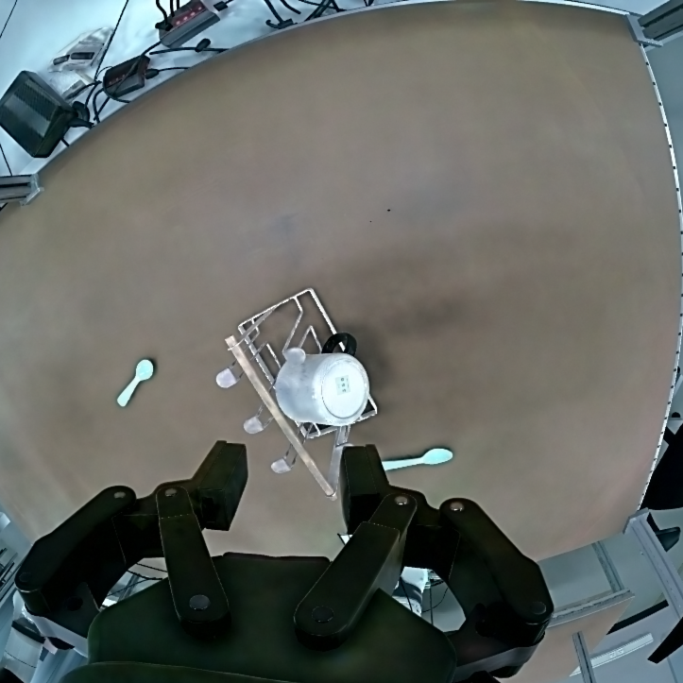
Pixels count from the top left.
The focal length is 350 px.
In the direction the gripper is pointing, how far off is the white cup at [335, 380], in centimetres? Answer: Roughly 23.5cm.
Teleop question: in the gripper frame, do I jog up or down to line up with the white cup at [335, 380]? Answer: Move the gripper down.
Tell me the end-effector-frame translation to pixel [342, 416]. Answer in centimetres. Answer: You'd move 3.9cm right, 5.6cm down and 23.2cm forward.
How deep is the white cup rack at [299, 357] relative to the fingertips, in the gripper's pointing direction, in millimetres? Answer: Approx. 214mm.
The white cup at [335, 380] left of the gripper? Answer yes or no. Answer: No
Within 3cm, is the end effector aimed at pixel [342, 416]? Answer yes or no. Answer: No
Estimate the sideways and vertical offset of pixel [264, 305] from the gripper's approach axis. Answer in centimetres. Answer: You'd move 7.1cm left and 7.2cm up.
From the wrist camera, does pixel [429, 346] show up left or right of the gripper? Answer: Looks like right.
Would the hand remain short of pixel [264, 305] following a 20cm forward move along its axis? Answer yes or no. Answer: Yes
